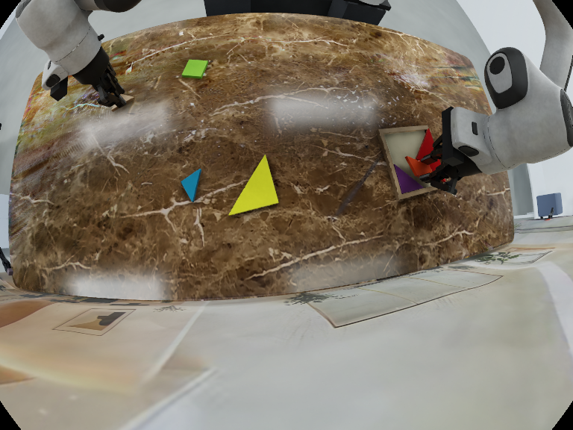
Operator: Tell me the distance from the viewpoint to the square wooden tray at (389, 139). Measure in m. Round it. Answer in a sentence.
Robot: Its depth is about 0.47 m.
Operator: what is distance of the spot at pixel (155, 30) to the camera
Measure in m. Round it. Answer in a sentence.
Robot: It's about 0.43 m away.
Operator: How far is the square wooden tray at (389, 139) away from the spot at pixel (492, 203) (m)? Round it. Tell me briefly.
Robot: About 0.41 m, straight-line.
